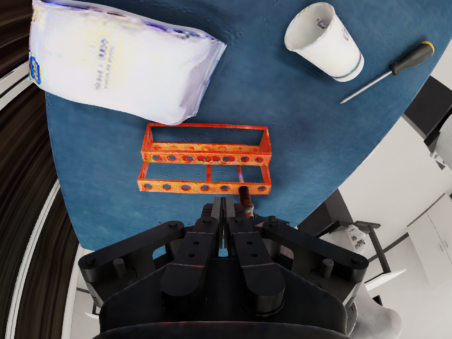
Input: What's the range from the camera to the white bag @ column 80, row 61?
Output: 17.3 centimeters
Input: lateral/vertical alignment correction for the white paper cup @ column 326, row 37
Output: 10.2 centimeters right, then 15.3 centimeters up
Input: For the fingers to point straight at the orange rack @ column 215, row 148, how much horizontal and vertical travel is needed?
Output: 1.4 centimeters left, then 1.9 centimeters up
Input: The white bag @ column 80, row 61, relative to the gripper: left side or right side?
Output: left
Input: For the next grasp on the spot at pixel column 173, row 186, shift left or shift right?
Output: left
